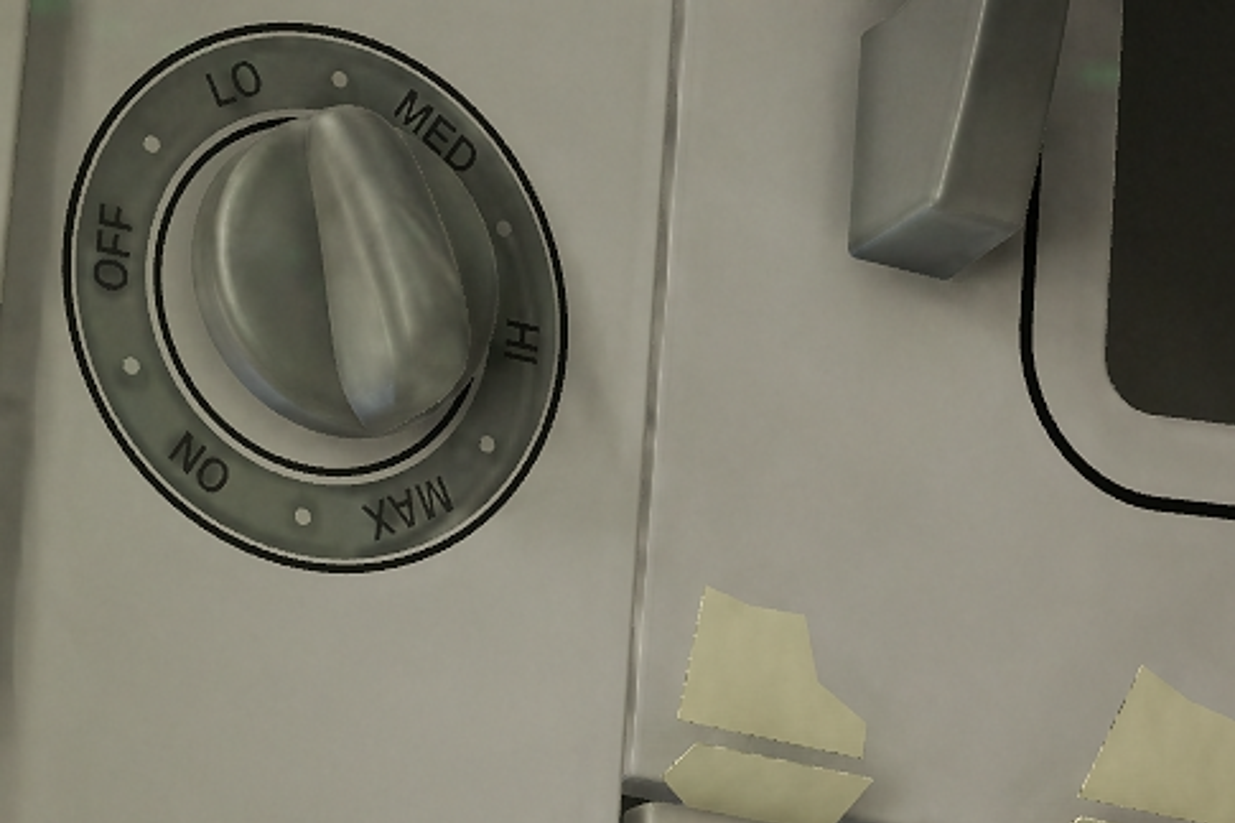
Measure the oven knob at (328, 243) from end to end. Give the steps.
Real size ≈ 3.4 cm
Endpoints: (272, 130), (418, 422)
Size in pixels = √((418 − 272)² + (422 − 130)²) = 326 px
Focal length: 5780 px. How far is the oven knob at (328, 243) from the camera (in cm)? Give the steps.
Distance = focal length × real size ÷ size in pixels = 5780 × 3.4 ÷ 326 = 60.3 cm
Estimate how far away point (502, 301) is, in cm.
61.7
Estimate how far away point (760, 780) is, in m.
0.615
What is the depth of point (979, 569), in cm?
64.1
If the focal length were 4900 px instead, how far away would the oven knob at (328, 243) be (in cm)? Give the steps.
Distance = focal length × real size ÷ size in pixels = 4900 × 3.4 ÷ 326 = 51.1 cm
